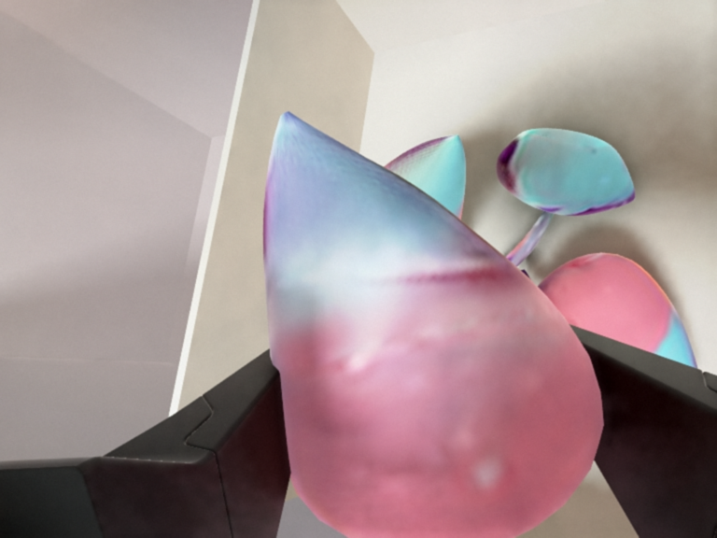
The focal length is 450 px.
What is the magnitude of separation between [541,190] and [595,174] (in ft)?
0.097

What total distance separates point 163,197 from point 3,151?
34.5cm

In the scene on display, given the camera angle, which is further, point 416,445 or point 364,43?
point 364,43

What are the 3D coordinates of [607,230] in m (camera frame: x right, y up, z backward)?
(0.163, 0.025, -0.293)

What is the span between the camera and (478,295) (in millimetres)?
75

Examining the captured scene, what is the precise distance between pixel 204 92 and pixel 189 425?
3.579 feet

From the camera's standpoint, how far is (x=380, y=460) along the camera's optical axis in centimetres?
7.3

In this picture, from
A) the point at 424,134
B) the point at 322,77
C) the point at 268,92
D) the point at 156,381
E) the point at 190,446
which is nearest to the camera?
the point at 190,446

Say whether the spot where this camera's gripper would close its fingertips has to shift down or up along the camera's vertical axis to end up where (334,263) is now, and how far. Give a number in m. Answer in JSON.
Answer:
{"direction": "up", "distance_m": 0.021}

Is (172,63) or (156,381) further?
(172,63)

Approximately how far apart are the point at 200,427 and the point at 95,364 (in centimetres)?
101.5

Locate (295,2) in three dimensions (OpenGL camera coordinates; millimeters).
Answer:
(-45, 190, -319)

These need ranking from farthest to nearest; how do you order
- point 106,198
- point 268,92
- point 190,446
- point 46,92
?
point 106,198 → point 46,92 → point 268,92 → point 190,446

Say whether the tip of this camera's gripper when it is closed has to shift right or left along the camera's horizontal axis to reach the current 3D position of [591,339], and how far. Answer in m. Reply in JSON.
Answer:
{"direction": "right", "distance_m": 0.035}

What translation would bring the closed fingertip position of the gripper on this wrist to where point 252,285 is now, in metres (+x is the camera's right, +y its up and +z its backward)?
(-0.084, 0.010, -0.183)

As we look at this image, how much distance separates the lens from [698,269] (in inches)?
10.42

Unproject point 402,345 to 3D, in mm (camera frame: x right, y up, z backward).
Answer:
(7, -12, -72)

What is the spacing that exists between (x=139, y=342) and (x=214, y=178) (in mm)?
464

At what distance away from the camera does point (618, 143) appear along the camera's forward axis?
0.986 ft

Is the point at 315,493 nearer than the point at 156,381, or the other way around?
the point at 315,493

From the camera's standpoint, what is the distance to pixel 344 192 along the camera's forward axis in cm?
7.8

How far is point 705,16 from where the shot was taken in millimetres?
291

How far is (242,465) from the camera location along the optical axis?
0.068 meters

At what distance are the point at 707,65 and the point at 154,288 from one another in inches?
44.47

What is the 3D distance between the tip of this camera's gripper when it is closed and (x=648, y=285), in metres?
0.179

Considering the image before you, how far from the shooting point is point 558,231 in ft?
1.008

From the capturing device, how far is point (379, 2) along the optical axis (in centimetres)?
35.7
